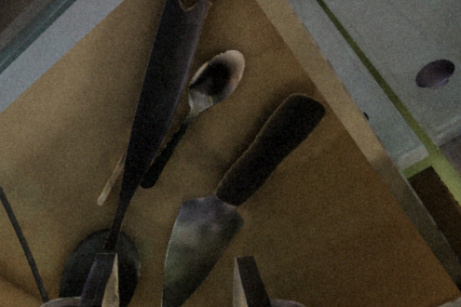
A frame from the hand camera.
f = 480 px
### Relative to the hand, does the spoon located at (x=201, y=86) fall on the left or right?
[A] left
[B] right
B

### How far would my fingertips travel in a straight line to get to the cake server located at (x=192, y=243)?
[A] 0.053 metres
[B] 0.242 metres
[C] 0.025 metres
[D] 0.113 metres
B

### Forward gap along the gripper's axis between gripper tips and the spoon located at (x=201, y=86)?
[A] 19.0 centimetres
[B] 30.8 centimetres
A

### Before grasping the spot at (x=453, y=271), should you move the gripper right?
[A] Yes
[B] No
A

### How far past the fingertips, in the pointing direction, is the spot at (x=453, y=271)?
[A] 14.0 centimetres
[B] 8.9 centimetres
A

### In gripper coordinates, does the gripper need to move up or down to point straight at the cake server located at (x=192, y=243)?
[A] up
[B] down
B

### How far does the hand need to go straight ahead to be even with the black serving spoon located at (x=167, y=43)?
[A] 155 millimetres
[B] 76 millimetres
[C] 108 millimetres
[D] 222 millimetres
A

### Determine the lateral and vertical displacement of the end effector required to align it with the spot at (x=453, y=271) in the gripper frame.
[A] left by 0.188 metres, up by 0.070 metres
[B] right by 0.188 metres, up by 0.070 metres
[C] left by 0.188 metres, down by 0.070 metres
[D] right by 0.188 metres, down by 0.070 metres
D

